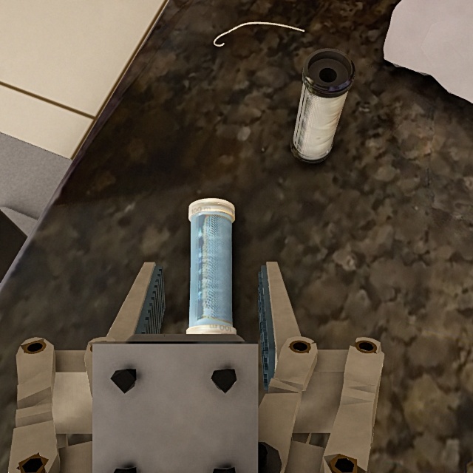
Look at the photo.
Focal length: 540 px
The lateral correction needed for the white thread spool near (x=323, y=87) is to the right.
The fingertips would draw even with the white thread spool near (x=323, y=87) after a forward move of 2.6 cm.
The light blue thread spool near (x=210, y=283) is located 0.7 cm from the end effector's fingertips.
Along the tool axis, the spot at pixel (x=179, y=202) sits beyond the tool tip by 5.2 cm.
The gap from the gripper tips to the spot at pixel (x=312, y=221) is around 6.5 cm.
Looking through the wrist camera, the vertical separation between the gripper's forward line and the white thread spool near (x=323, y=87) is 7.2 cm up.
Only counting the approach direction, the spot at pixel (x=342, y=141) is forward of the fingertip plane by 7.5 cm.
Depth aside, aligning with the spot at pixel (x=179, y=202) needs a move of 1.7 cm to the left and 1.6 cm up.
